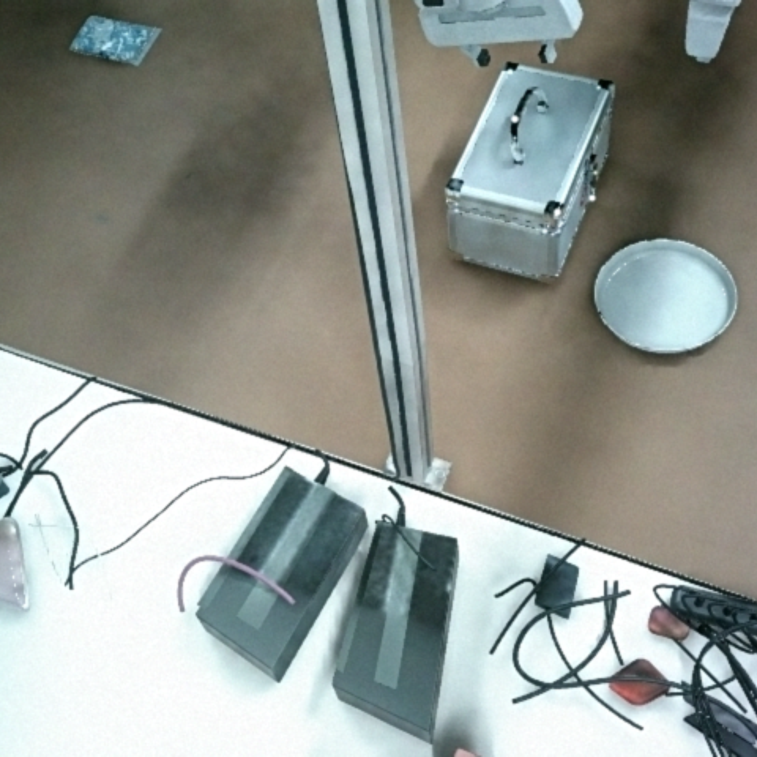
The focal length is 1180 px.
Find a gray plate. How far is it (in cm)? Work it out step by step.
Location: (685, 276)
Endpoints: (594, 296), (736, 296)
Size in pixels = 736 - 594 = 142 px
Physical size ≈ 18.3 cm
Depth = focal length × physical size / size in pixels = 1180 × 18.3 / 142 = 152.1 cm
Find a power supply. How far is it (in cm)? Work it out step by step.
Location: (283, 529)
Endpoints: (233, 651), (334, 492)
Size in pixels = √((334 - 233)² + (651 - 492)²) = 188 px
Physical size ≈ 23.4 cm
Depth = focal length × physical size / size in pixels = 1180 × 23.4 / 188 = 146.9 cm
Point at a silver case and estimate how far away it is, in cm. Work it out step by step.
Location: (503, 204)
Endpoints: (491, 267), (562, 72)
Size in pixels = √((562 - 491)² + (267 - 72)²) = 208 px
Physical size ≈ 28.7 cm
Depth = focal length × physical size / size in pixels = 1180 × 28.7 / 208 = 162.8 cm
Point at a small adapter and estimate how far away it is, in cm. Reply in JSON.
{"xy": [551, 589], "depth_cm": 142.5}
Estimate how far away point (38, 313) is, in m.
1.797
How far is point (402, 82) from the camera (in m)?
1.911
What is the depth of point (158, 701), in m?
1.454
